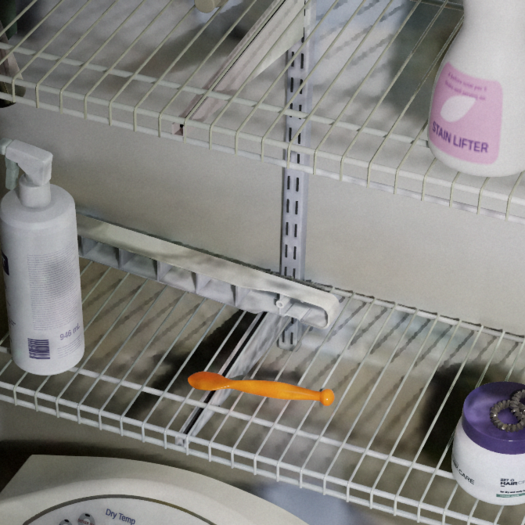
**Question:** From where this photo was taken, how far away is the orange plastic utensil?
**Answer:** 6.3 feet

**Question:** Which is further off, the white jar seen at column 471, row 462 or the ribbed plastic strip?
**Answer:** the ribbed plastic strip

**Question:** please estimate depth for the white bottle seen at column 38, row 263
**Answer:** 6.0 feet

